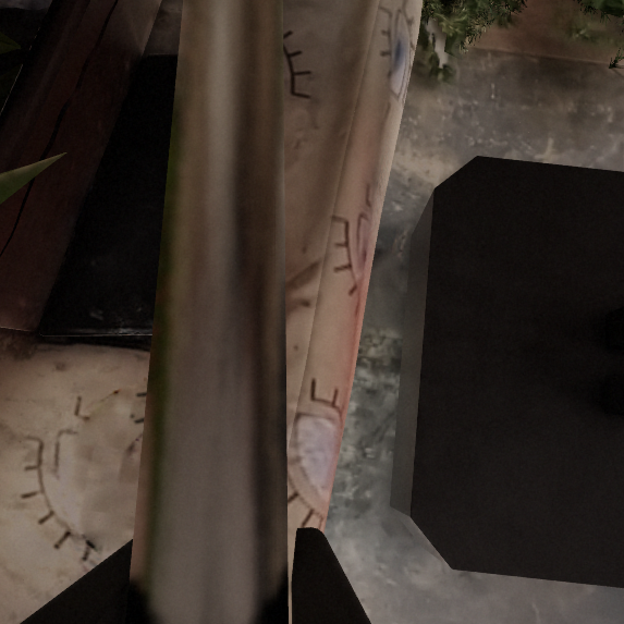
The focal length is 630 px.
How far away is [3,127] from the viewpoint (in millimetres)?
225

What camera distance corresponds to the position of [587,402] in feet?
2.919

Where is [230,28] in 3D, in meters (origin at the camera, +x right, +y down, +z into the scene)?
(-0.012, -0.042, 0.096)

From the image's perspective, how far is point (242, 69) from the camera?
0.301ft

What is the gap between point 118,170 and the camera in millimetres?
354

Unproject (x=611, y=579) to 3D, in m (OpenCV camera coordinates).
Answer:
(0.402, 0.359, 0.836)

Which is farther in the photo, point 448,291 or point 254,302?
point 448,291

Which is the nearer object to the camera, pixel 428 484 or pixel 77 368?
pixel 77 368

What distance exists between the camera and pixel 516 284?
0.928m

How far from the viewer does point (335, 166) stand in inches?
14.23

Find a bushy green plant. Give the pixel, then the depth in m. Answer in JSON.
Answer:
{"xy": [457, 12], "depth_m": 1.139}

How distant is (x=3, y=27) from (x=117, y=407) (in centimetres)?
18.7

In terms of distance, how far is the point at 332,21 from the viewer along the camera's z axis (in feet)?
1.256

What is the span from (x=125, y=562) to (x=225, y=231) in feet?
0.130

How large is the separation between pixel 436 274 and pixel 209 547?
89.3 cm

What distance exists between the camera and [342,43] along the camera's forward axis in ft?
1.245

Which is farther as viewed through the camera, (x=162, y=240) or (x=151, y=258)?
(x=151, y=258)

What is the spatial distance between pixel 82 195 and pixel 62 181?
0.034 m
